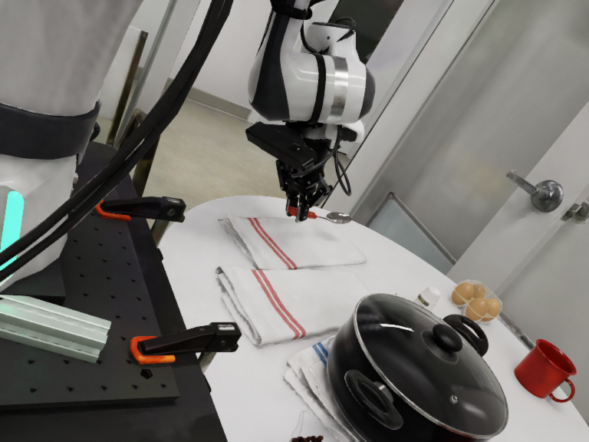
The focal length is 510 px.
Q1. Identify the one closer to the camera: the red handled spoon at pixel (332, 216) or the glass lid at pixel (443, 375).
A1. glass lid

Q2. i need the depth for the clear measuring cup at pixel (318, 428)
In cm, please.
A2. 53.5

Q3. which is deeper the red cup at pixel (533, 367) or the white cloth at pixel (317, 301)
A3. red cup

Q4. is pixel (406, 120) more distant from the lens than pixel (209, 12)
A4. Yes

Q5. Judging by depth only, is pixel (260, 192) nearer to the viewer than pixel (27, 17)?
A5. No

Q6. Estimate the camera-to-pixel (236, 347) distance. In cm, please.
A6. 49.2

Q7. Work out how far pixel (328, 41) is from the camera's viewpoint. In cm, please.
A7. 74.9

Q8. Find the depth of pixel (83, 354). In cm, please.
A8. 40.2

